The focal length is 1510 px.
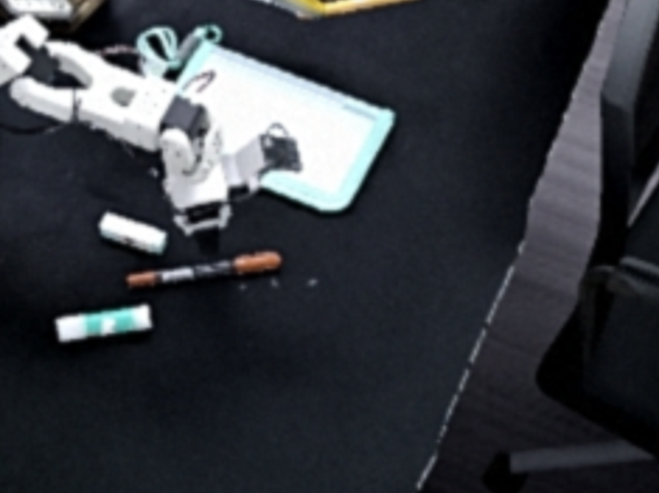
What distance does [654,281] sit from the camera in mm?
1449

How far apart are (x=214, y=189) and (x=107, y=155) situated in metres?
0.220

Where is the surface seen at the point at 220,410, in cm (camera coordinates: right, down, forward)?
(-9.7, 14.6, 133.8)

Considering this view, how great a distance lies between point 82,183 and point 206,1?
0.258 m

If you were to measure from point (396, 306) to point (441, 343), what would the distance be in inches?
2.21

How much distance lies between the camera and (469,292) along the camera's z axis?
1.412m

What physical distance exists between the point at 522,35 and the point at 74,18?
460 mm

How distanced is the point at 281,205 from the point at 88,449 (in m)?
0.310

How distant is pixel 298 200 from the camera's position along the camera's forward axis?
1.464m

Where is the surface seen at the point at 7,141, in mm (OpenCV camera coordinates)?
(-315, -102, 1488)

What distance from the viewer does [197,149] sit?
4.175 ft

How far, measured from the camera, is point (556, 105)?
5.038 ft

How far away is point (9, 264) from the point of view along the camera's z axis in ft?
4.630

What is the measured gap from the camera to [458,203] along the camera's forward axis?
147.0 centimetres

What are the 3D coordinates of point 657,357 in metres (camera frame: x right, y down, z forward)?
(0.375, 0.126, 1.722)

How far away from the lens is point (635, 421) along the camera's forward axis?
5.538 ft

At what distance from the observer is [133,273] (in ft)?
4.632
